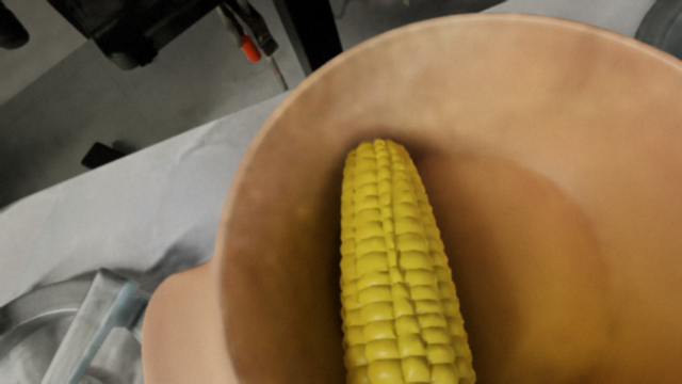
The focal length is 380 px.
| the toy corn cob @ (401, 258) camera range | 4 in |
| the surface at (134, 186) depth | 8 in |
| the surface at (287, 344) → the surface at (134, 186) length | 5 in |
